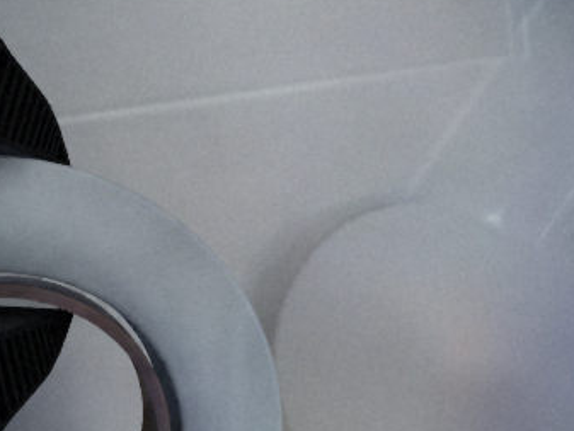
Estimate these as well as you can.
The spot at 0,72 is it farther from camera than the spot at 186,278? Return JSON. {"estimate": false}
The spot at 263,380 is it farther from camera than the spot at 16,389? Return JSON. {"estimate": true}
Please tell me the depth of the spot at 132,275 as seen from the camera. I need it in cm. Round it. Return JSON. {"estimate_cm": 17}
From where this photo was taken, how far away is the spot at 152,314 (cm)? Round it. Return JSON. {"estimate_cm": 17}
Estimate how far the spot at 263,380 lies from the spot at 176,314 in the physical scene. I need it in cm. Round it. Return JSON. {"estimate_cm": 3}
